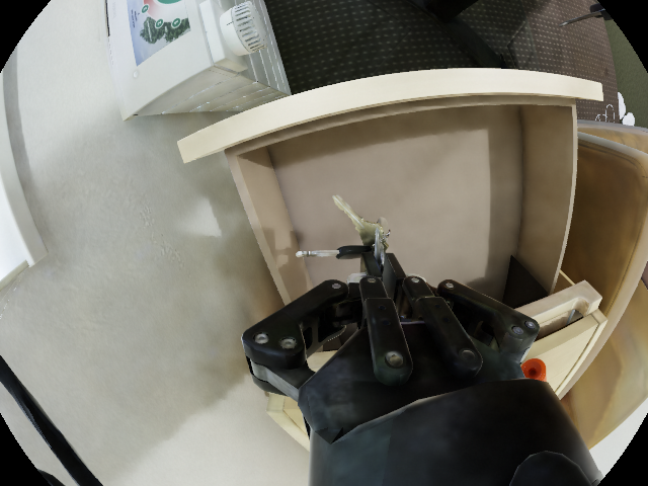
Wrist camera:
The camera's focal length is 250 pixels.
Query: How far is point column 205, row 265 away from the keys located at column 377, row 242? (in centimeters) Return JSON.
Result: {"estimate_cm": 26.8}
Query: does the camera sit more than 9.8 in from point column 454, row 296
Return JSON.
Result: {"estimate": false}
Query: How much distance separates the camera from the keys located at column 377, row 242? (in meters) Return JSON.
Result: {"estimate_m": 0.155}
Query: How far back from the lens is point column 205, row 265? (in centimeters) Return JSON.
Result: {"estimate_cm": 32.8}
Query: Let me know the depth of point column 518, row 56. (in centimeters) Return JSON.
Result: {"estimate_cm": 53.6}
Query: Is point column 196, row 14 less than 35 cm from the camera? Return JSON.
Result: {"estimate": true}
